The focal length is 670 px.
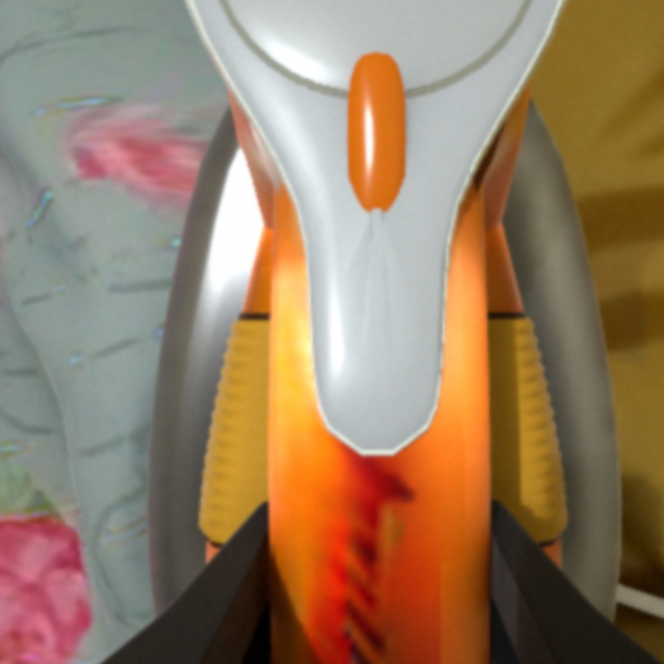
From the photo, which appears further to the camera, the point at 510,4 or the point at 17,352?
the point at 17,352

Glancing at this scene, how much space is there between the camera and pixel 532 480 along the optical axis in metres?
0.131

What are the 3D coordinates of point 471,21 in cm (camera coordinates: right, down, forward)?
(1.8, -4.0, 8.5)

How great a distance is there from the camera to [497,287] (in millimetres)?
132

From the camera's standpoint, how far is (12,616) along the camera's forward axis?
0.908 feet

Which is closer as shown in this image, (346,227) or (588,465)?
(346,227)

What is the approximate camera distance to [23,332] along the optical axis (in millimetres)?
276

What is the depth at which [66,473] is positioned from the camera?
278 mm

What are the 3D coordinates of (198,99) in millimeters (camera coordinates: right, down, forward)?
(-44, -78, 230)

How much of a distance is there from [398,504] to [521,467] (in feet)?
0.180

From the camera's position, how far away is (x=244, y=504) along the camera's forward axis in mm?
135

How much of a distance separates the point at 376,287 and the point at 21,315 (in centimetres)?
21.1

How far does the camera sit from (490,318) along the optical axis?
13.0 cm

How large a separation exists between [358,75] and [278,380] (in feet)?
0.134

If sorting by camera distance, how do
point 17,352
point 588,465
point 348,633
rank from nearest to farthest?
point 348,633 → point 588,465 → point 17,352

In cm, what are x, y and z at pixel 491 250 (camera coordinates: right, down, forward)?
(3.2, -1.6, 13.2)

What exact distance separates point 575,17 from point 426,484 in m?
0.252

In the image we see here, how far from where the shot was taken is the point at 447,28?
0.281 feet

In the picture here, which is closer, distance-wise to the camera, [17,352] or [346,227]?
[346,227]

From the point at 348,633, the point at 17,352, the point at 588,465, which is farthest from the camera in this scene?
the point at 17,352

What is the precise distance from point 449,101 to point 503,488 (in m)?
0.077

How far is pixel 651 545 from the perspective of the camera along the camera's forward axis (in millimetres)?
259

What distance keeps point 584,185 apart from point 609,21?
0.070 meters
